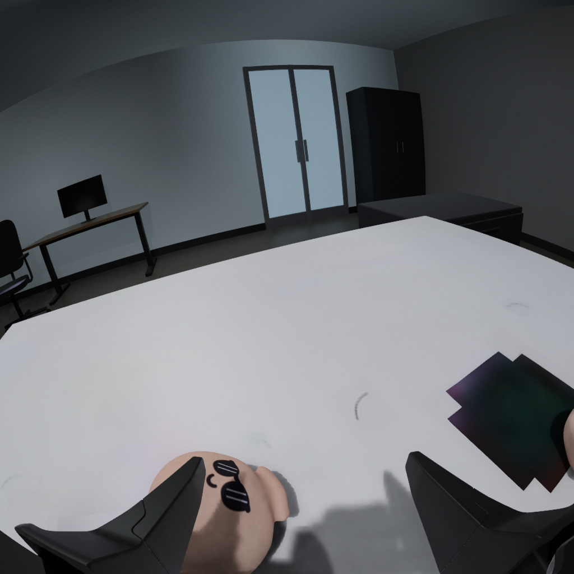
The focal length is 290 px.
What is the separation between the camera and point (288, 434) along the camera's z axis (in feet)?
0.785

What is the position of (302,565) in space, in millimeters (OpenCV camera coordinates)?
(10, 188, 129)

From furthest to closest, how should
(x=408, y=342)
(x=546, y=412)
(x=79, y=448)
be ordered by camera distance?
1. (x=408, y=342)
2. (x=79, y=448)
3. (x=546, y=412)

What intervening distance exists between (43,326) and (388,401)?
2.272 ft

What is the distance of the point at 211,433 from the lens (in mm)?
247

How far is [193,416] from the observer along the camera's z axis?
0.267m

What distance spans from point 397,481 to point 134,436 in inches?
9.98

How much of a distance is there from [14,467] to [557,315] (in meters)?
0.760

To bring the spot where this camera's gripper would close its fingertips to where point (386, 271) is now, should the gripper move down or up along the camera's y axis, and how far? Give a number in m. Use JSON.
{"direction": "up", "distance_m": 0.105}

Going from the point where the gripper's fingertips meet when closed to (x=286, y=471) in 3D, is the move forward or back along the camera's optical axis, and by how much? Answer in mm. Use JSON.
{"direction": "forward", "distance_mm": 101}

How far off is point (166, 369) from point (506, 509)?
0.368 m

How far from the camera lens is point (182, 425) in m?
0.256

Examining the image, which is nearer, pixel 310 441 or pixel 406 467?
pixel 406 467

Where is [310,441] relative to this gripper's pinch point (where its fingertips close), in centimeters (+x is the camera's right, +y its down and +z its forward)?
(1.2, 6.1, 12.5)

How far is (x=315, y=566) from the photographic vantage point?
0.127m

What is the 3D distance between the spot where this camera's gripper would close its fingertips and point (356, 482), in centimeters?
12.2

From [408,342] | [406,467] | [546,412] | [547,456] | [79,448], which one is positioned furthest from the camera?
[408,342]

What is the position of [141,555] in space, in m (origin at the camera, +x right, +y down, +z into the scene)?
(-0.040, 0.074, 0.047)

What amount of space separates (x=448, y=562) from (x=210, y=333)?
38.8 cm

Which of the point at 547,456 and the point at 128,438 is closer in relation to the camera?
the point at 547,456

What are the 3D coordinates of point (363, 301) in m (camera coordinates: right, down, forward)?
(0.118, 0.022, 0.433)

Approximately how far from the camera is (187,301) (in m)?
0.507

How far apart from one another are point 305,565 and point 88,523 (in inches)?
7.32

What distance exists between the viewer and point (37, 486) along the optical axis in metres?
0.166

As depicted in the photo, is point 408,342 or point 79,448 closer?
point 79,448

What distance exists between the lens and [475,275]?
1.491ft

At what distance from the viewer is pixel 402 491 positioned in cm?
16.9
